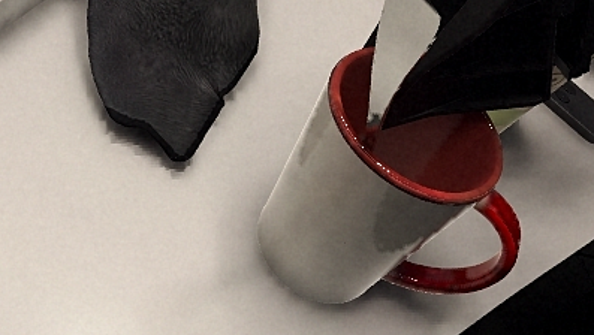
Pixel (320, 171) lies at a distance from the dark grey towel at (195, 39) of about 0.158 m.
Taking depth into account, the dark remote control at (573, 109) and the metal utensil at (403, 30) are 0.409 m apart.
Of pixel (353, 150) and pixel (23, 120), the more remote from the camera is pixel (23, 120).
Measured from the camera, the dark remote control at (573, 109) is 0.573 m away.
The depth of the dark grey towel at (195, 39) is 0.424 m.
